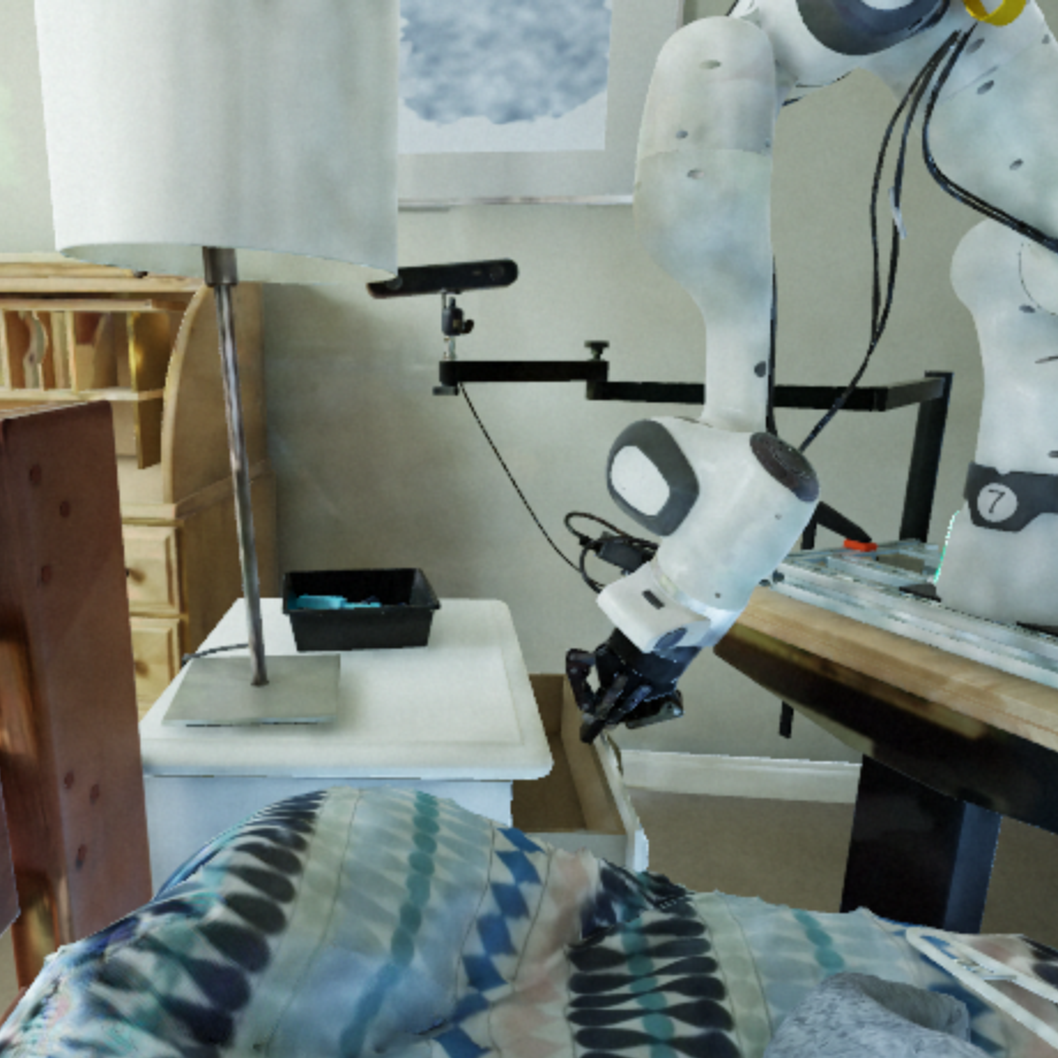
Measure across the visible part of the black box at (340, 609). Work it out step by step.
Actual size ≈ 16.9 cm
Endpoints: (281, 612), (441, 606)
Apparent size = √((441 − 281)² + (612 − 606)²) = 160 px
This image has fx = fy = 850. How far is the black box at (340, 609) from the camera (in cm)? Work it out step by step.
Distance from the camera = focal length × actual size / apparent size = 850 × 16.9 / 160 = 89.8 cm
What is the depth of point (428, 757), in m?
0.687
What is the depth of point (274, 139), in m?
0.568
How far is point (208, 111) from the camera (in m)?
0.545
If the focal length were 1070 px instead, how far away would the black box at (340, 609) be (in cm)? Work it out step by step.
Distance from the camera = focal length × actual size / apparent size = 1070 × 16.9 / 160 = 113.0 cm
